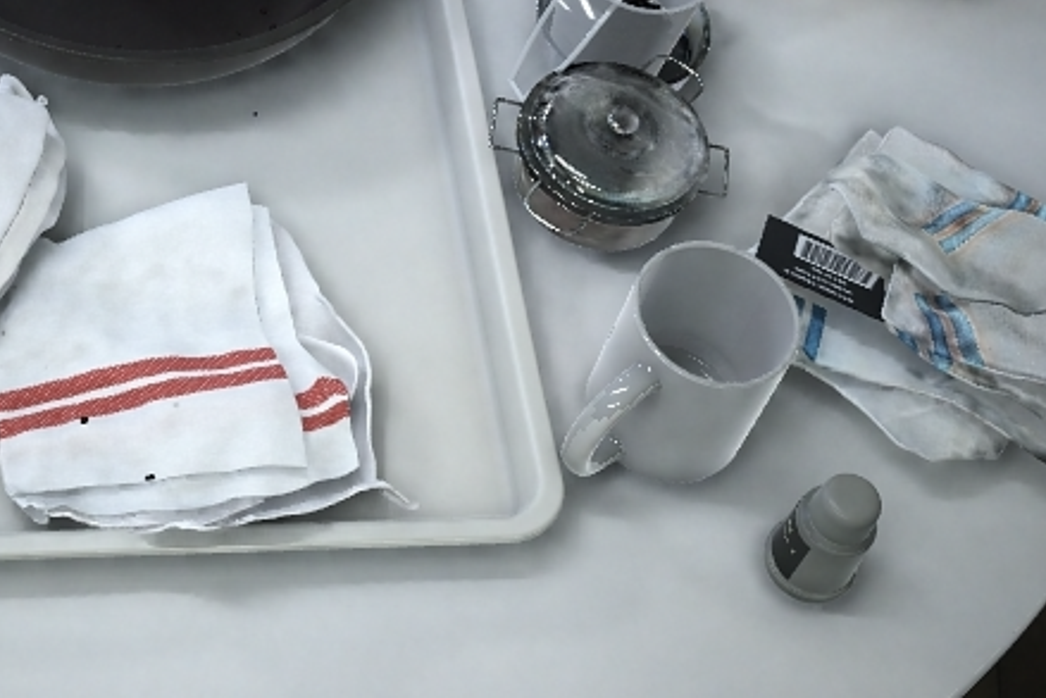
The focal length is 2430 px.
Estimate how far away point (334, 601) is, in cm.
113.3
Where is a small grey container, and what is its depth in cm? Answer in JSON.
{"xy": [832, 556], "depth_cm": 113.4}
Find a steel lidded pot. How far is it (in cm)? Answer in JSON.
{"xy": [611, 229], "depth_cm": 124.9}
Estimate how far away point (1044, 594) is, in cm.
119.1
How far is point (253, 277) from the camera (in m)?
1.193
